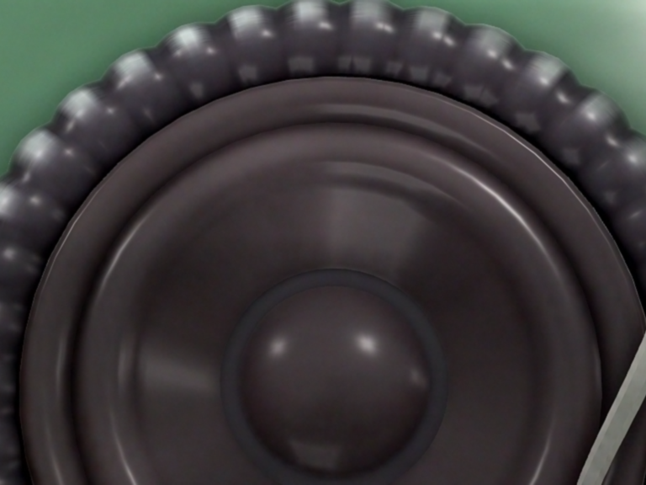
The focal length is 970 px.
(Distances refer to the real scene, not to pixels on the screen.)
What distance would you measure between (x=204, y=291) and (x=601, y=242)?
29 mm

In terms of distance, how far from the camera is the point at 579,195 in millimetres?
70

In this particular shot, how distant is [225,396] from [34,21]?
0.05m

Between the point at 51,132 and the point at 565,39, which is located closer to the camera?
the point at 51,132

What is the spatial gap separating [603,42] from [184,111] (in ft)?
0.16

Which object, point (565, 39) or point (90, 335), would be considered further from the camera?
point (565, 39)

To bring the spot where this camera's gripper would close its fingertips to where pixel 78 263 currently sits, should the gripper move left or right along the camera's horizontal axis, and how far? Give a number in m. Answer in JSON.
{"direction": "left", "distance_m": 0.019}

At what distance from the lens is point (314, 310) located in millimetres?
74

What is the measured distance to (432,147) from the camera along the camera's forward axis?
7.3 cm

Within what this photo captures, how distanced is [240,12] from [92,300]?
0.03 metres

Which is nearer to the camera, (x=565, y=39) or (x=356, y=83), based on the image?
(x=356, y=83)

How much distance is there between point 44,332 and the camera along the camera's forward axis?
68 mm

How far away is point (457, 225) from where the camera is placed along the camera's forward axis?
0.239ft

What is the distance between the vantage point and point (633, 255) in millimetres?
70

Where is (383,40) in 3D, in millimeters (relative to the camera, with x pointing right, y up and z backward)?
(5, 15, -73)

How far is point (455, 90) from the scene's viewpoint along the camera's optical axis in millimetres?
73

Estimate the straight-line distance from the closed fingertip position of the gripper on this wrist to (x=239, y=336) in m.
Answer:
0.009

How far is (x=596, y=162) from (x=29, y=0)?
0.208ft

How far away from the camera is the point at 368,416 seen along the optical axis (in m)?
0.07

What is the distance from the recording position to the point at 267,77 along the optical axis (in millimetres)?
74

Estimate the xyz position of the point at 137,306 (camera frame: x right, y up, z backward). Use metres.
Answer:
(-0.013, -0.005, -0.070)

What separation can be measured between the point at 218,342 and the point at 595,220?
29mm

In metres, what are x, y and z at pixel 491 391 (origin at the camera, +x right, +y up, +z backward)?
(0.012, -0.011, -0.072)

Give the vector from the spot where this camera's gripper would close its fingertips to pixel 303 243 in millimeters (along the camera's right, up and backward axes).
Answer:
(-3, 4, -4)
